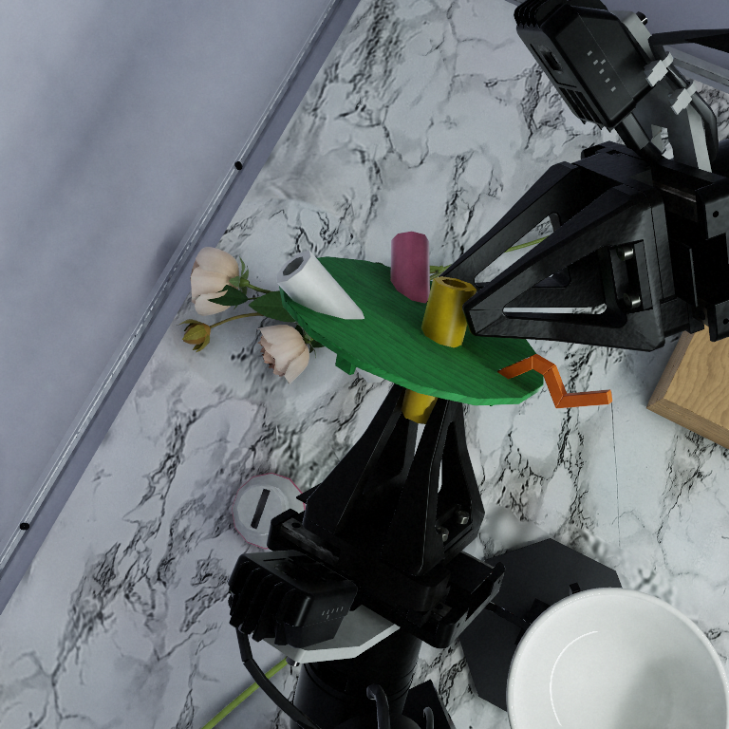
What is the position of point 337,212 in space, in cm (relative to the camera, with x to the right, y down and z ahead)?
(-2.7, -15.3, 81.4)

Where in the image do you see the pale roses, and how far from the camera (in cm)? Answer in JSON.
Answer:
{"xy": [207, 289], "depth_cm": 73.8}

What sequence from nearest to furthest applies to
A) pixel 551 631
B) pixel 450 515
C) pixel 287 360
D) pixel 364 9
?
pixel 450 515 < pixel 551 631 < pixel 287 360 < pixel 364 9

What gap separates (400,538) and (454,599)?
1.94 inches

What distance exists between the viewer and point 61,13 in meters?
0.52

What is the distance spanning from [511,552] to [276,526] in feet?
1.27

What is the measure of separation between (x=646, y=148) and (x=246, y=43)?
536 mm

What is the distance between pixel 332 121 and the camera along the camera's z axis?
835 millimetres

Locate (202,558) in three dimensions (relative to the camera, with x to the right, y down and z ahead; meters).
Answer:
(-0.150, 0.180, 0.751)

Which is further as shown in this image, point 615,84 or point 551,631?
point 551,631

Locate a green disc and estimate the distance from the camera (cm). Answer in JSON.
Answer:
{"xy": [375, 322], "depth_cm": 34.1}

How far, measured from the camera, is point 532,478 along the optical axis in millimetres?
745

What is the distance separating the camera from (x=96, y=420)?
31.81 inches

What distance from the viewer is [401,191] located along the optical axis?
813 millimetres

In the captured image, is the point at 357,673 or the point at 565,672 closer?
the point at 357,673

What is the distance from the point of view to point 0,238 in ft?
1.88

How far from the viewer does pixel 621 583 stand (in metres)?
0.72

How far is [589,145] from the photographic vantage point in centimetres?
80.9

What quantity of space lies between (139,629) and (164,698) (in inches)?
2.53
